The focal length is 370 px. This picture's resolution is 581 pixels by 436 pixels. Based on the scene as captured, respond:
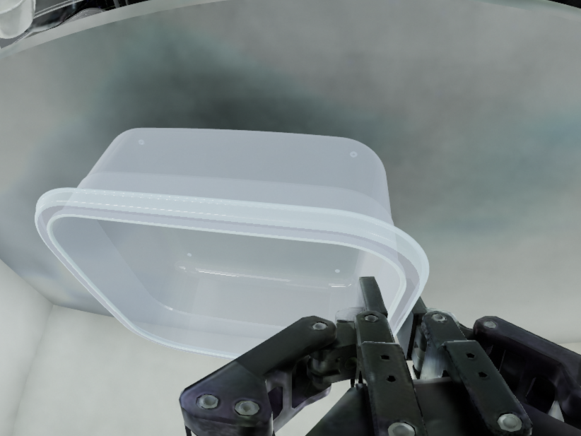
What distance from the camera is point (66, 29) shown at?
0.405ft

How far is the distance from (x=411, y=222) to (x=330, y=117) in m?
0.073

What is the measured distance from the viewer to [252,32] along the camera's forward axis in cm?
11.3

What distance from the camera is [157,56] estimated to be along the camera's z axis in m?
0.123

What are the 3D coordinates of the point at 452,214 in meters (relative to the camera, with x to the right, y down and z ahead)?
(0.079, -0.002, 0.169)

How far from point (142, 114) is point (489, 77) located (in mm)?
138

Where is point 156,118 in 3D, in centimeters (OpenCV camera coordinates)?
(-5.8, -4.3, 14.8)

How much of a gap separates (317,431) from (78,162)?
0.176m

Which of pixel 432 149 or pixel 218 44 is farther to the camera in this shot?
pixel 432 149

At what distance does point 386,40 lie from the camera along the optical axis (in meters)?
0.108

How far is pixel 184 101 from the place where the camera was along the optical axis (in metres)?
0.139

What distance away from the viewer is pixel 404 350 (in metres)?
0.137

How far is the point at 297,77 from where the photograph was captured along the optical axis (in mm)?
125

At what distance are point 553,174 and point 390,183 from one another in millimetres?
77

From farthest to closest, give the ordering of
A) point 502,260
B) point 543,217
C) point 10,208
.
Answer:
point 10,208, point 502,260, point 543,217

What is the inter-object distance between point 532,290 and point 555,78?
0.553ft

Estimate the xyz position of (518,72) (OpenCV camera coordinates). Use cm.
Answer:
(7.8, -5.1, 10.5)

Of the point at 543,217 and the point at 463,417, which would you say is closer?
the point at 463,417

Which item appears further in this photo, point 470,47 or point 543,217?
point 543,217

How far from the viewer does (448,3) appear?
93 mm

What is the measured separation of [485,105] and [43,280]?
16.51 inches

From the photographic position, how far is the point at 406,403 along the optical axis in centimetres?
7.4

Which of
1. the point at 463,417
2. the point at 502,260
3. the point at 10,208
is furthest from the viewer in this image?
the point at 10,208
